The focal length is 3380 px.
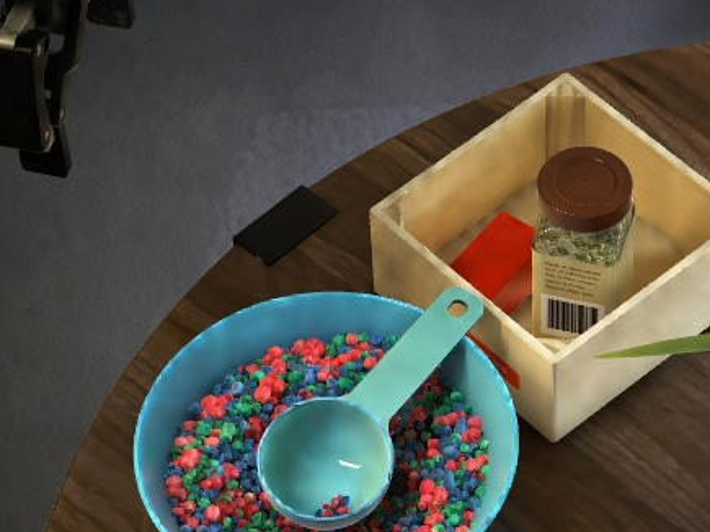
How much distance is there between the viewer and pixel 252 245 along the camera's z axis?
1693 mm

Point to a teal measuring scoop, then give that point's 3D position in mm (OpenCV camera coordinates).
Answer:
[333,467], at (-10, 93, 1555)

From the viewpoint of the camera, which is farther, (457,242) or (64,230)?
(64,230)

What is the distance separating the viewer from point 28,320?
2.465 metres

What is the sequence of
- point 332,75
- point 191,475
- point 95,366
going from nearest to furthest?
point 191,475 → point 95,366 → point 332,75

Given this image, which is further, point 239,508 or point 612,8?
point 612,8

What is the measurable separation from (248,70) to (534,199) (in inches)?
36.51

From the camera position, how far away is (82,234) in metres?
2.513

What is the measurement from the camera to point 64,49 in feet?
4.758

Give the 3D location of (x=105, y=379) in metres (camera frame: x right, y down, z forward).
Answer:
(-0.179, 0.081, 2.425)

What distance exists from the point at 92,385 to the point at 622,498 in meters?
0.894

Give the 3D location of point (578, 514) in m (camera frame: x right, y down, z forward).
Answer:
(0.105, 0.116, 1.581)

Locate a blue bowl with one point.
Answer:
(323, 312)

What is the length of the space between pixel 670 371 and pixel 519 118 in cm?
14.6

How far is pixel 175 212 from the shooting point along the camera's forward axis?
2.519 meters

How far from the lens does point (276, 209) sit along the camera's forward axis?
1707 mm

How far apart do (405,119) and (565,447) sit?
0.978 m

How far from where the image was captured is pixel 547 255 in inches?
62.43

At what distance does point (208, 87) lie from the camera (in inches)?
102.28
